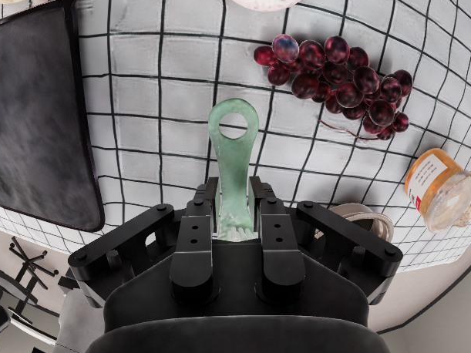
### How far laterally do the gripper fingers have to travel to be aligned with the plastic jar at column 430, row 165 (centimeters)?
right 22.8 centimeters

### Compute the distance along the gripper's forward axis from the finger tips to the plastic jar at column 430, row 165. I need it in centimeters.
4.7 centimeters

